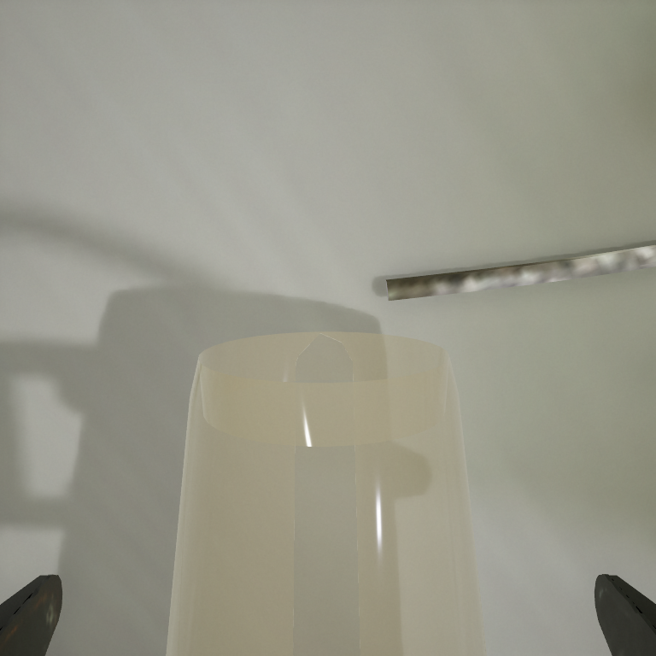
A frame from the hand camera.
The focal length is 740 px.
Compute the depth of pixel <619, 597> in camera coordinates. 10.6 centimetres from the camera.
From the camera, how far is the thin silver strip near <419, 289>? Estimated at 13.0 centimetres.
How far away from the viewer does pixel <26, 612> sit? Depth: 10.2 centimetres.
